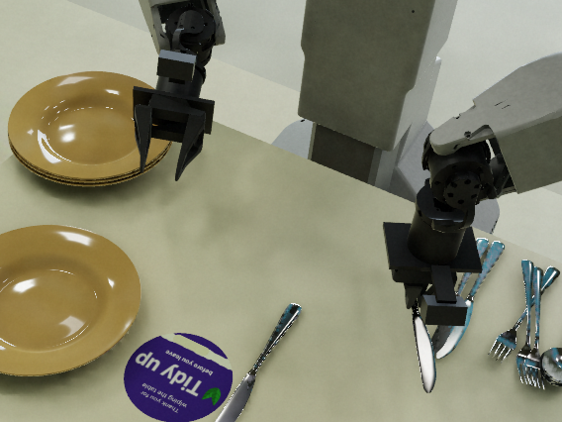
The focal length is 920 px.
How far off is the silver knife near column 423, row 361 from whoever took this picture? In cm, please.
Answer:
101.4 cm
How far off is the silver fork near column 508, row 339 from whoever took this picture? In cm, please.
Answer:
110.5 cm
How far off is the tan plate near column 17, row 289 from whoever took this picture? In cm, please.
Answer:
109.4 cm
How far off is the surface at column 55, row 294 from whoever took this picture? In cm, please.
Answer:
109.3 cm
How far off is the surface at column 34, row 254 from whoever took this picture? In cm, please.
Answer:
112.0 cm
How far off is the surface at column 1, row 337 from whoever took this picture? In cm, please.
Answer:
104.4 cm
